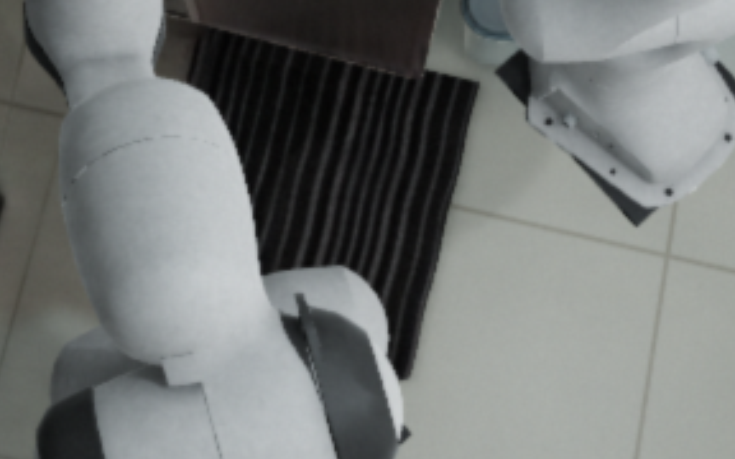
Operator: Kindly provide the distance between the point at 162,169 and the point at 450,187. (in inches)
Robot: 63.5 inches
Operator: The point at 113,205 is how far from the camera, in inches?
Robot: 46.0 inches
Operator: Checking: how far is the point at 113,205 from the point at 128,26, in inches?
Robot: 10.9 inches
